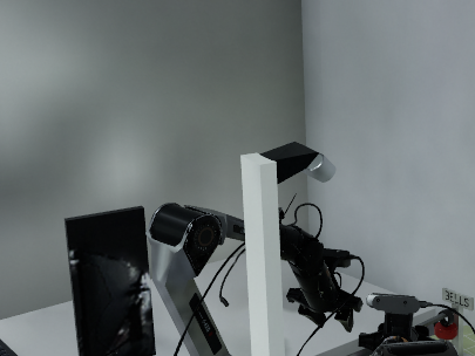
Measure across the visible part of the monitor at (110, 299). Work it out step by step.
Actual size ≈ 14.3 cm
Endpoints: (72, 306), (151, 293)
Size in pixels = √((151 - 72)² + (306 - 293)²) = 80 px
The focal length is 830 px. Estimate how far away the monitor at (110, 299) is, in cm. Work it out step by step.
Distance from the camera = focal length × actual size / size in pixels = 830 × 14.3 / 80 = 148.4 cm
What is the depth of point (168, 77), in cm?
211.6
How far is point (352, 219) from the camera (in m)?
2.201
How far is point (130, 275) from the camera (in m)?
1.562
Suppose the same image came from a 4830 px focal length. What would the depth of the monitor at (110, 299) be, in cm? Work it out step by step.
Distance from the camera = focal length × actual size / size in pixels = 4830 × 14.3 / 80 = 863.4 cm
